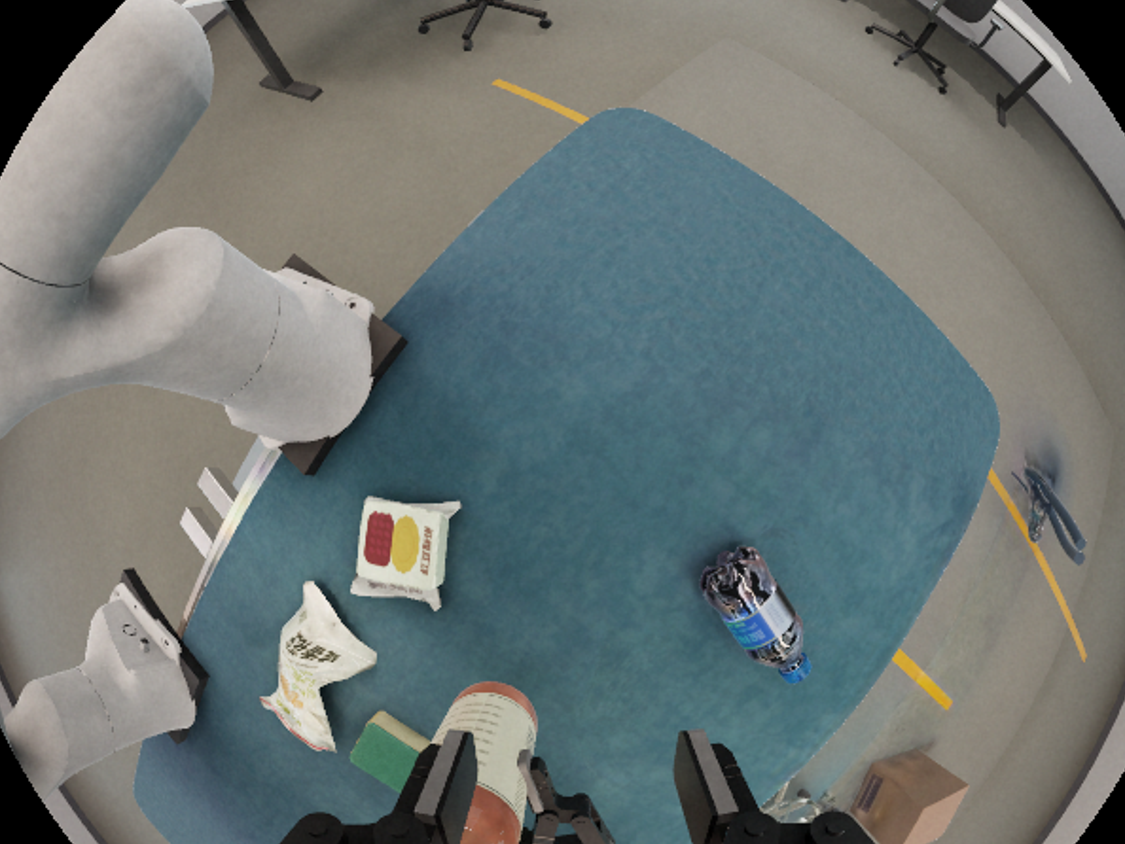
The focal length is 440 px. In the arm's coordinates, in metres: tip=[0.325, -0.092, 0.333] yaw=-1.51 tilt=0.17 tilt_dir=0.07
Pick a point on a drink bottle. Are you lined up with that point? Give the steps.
Drink bottle: at (750, 583)
Where the gripper would land: (575, 581)
Gap right in the image ~ 0.145 m
Gap up in the image ~ 0.004 m
Image right, in the arm's axes = (cos(yaw), sin(yaw)) = (cos(-1.51), sin(-1.51)) = (0.061, -0.998)
Image up, in the arm's axes = (-sin(yaw), cos(yaw)) = (0.998, 0.061)
Move = gap right * image right + gap up * image up = 0.145 * (0.061, -0.998) + 0.004 * (0.998, 0.061) = (0.013, -0.144) m
New position = tip + move = (0.325, -0.092) + (0.013, -0.144) = (0.338, -0.236) m
Length of the move = sqrt(0.013**2 + (-0.144)**2) = 0.145 m
Lined up (within 0.02 m)? 0.145 >= 0.02, so no
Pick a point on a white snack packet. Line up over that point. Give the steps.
White snack packet: at (400, 549)
Where the gripper would land: (575, 581)
Gap right in the image ~ -0.154 m
Gap up in the image ~ 0.029 m
Image right, in the arm's axes = (cos(yaw), sin(yaw)) = (cos(-1.51), sin(-1.51)) = (0.061, -0.998)
Image up, in the arm's axes = (-sin(yaw), cos(yaw)) = (0.998, 0.061)
Move = gap right * image right + gap up * image up = -0.154 * (0.061, -0.998) + 0.029 * (0.998, 0.061) = (0.020, 0.155) m
New position = tip + move = (0.325, -0.092) + (0.020, 0.155) = (0.345, 0.063) m
Length of the move = sqrt(0.020**2 + 0.155**2) = 0.156 m
Already lined up (within 0.02 m)? 0.156 >= 0.02, so no
